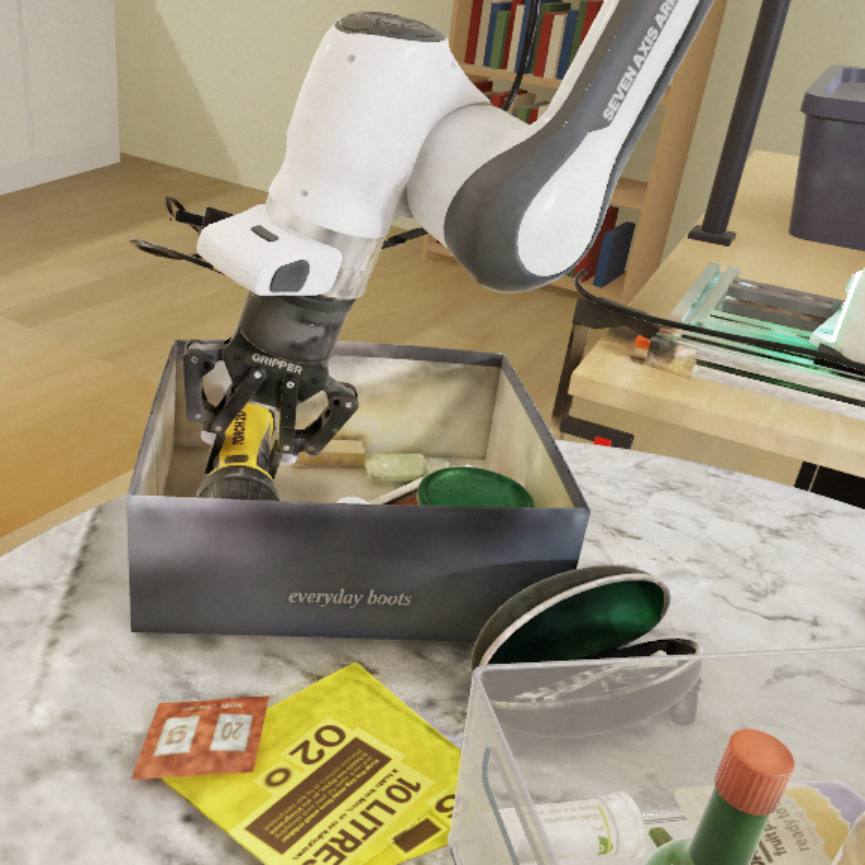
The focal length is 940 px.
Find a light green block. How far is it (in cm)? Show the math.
Position in the image: (394, 473)
Edges: (366, 469), (427, 466)
Size in the image = √((427 − 366)² + (469 − 466)²) = 61 px
Actual size ≈ 5.8 cm
Distance = focal length × actual size / size in the image = 940 × 5.8 / 61 = 89.4 cm
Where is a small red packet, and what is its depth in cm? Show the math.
Position in the image: (185, 729)
Edges: (144, 740), (261, 734)
Size in the image = √((261 − 144)² + (740 − 734)²) = 117 px
Actual size ≈ 7.2 cm
Distance = focal length × actual size / size in the image = 940 × 7.2 / 117 = 57.8 cm
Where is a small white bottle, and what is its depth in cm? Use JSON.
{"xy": [601, 829], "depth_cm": 50.2}
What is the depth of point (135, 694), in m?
0.612
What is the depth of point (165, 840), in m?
0.517
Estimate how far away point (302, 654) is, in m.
0.656
